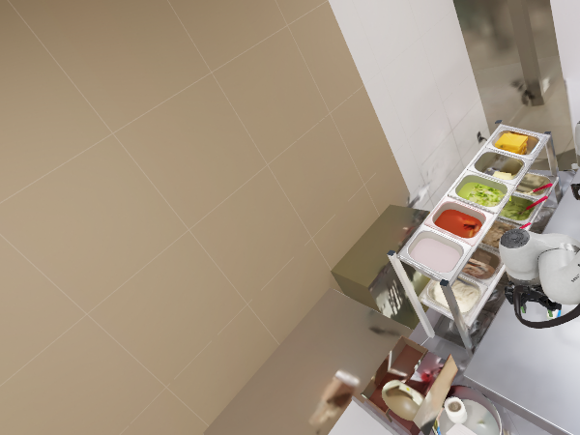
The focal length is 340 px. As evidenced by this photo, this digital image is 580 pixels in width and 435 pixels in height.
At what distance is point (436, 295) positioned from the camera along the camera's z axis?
4.219ft

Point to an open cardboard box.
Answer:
(395, 392)

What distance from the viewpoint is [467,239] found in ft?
3.759

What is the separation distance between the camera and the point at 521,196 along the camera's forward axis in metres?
1.420

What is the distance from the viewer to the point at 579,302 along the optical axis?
2.644 ft

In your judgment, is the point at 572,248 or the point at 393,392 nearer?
the point at 572,248

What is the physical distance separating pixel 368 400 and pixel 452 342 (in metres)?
0.386

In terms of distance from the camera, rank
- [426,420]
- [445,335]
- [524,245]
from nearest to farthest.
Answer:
[524,245]
[426,420]
[445,335]

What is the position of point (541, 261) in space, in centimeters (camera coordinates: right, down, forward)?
(68.3, 10.3, 86.8)

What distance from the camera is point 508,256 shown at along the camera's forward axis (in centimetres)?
90.8

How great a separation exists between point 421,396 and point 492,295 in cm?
52.3

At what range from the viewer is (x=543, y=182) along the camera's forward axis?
57.53 inches

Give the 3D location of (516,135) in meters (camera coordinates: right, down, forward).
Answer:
(1.022, -0.357, 1.375)

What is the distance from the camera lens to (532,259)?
2.910ft

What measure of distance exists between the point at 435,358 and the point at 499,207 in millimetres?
587

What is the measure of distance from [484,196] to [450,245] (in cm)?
27.1

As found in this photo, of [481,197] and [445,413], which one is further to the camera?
[481,197]

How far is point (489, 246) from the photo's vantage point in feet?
4.355
